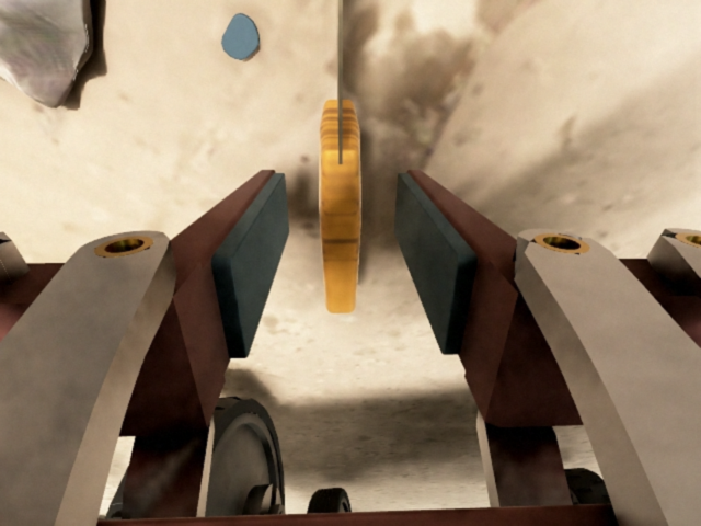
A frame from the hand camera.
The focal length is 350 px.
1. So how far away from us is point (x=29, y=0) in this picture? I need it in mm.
92
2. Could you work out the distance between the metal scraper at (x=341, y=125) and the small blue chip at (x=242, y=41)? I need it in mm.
52
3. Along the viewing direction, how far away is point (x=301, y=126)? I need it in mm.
135
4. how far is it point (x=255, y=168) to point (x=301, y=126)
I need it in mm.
28
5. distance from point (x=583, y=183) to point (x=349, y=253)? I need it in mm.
115
